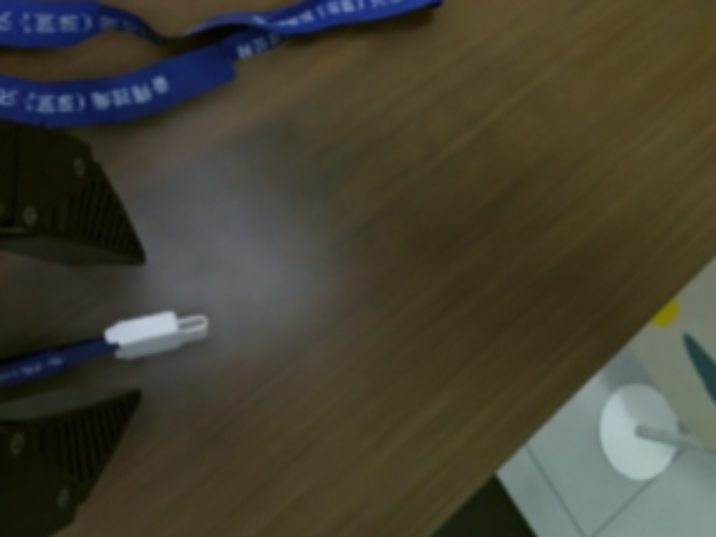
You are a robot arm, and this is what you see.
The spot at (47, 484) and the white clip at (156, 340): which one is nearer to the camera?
That's the spot at (47, 484).
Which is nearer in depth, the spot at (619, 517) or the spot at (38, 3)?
The spot at (38, 3).
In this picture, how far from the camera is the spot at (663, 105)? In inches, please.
About 14.3 inches from the camera.
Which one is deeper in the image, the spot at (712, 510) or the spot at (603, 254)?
It's the spot at (712, 510).
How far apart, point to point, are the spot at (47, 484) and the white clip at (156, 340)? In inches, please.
Close to 4.2 inches.
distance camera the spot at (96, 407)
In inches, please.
About 6.5 inches.
